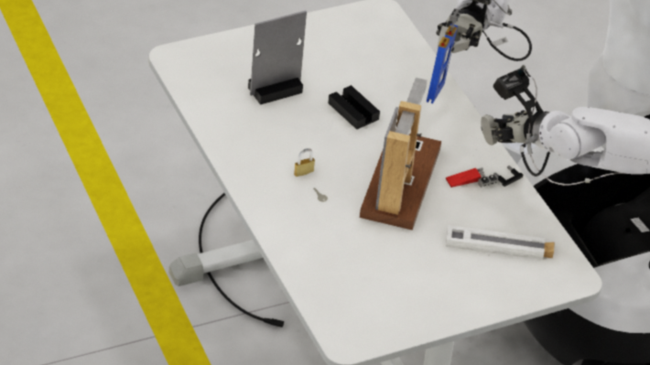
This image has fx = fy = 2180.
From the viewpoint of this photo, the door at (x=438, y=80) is 4.43 m away.
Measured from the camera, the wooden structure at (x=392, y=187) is 4.29 m away.
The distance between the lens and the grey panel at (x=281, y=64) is 4.58 m.
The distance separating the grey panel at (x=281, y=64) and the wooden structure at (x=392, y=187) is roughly 0.45 m.
